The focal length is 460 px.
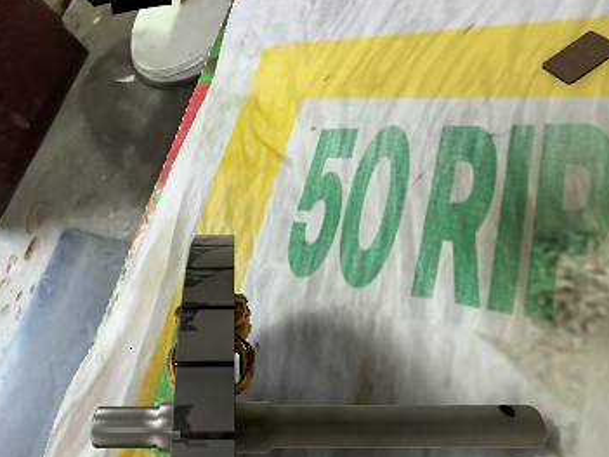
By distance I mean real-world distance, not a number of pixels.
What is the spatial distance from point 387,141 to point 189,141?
133 millimetres

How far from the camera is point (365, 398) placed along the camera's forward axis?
0.193 metres

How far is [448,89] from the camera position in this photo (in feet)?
0.780

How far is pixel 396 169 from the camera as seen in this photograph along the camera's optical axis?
0.756 feet

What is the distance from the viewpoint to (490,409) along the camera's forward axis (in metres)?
0.161

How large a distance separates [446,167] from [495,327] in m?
0.073

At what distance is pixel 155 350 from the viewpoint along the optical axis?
240 millimetres

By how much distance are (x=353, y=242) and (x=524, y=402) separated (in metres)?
0.089

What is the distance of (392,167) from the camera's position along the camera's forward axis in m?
0.231

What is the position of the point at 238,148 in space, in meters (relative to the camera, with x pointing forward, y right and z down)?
(0.277, -0.043, -0.050)

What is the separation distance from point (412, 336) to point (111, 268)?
0.630 meters

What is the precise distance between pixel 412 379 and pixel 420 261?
49 millimetres

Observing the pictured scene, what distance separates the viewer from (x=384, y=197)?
22.7 cm

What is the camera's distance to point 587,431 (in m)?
0.165

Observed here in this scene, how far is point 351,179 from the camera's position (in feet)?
0.779

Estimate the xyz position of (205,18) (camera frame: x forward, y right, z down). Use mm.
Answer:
(817, -189, -391)

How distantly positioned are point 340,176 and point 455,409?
12.1 cm

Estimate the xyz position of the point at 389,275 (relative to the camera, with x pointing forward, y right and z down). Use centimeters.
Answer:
(21.0, 3.4, 2.0)
